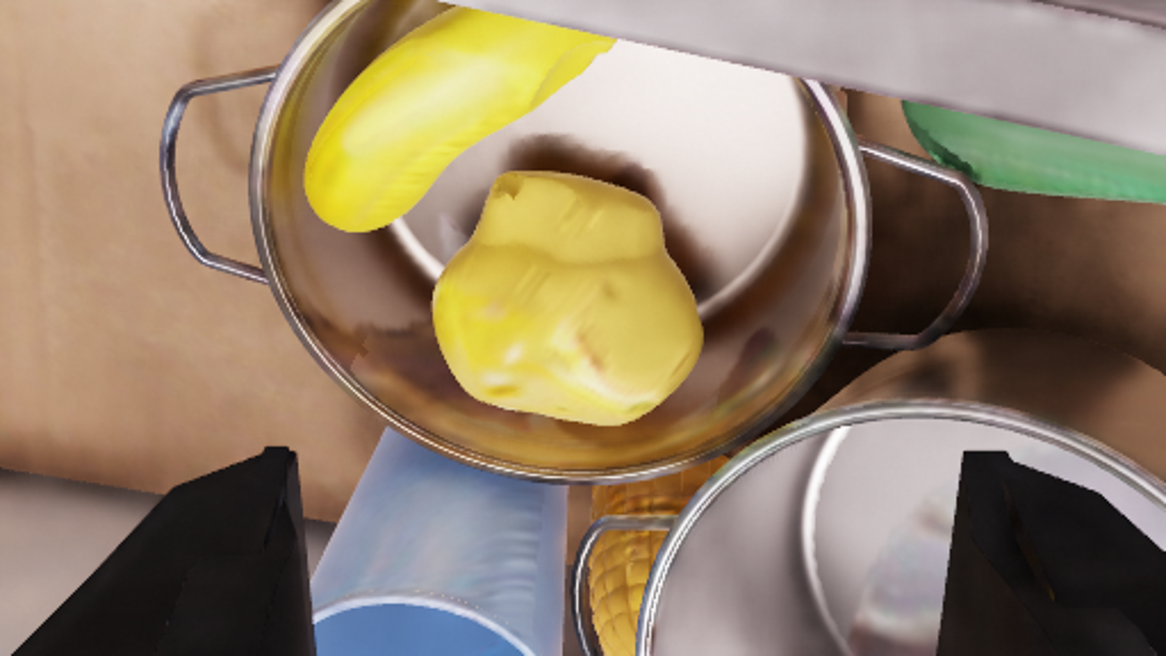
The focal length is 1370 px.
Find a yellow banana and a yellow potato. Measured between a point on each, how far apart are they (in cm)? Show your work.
Yellow banana: pixel (383, 146), depth ≈ 20.3 cm
Yellow potato: pixel (597, 320), depth ≈ 21.6 cm
Difference in the image plane ≈ 4.1 cm
Depth difference = 21.6 - 20.3 = 1.3 cm
Straight-line distance = √(difference in the image plane² + depth difference²) = √(4.1² + 1.3²) = 4.3 cm
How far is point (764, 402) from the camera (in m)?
0.219
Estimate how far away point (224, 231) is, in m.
0.252
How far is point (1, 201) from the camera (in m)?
0.253
